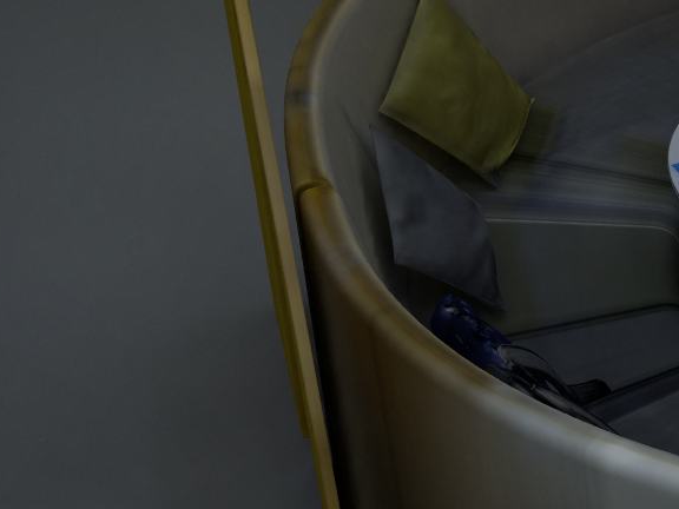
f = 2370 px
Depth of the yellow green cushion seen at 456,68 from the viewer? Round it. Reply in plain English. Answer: The depth of the yellow green cushion seen at 456,68 is 517 cm.
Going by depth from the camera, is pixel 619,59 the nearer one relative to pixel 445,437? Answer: No
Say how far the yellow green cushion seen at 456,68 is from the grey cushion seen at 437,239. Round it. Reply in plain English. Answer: The real-world distance between the yellow green cushion seen at 456,68 and the grey cushion seen at 437,239 is approximately 63 cm.
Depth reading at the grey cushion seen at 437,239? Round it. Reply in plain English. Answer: The distance between the lens and the grey cushion seen at 437,239 is 467 cm.
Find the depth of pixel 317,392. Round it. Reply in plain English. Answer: Pixel 317,392 sits 363 cm from the camera.
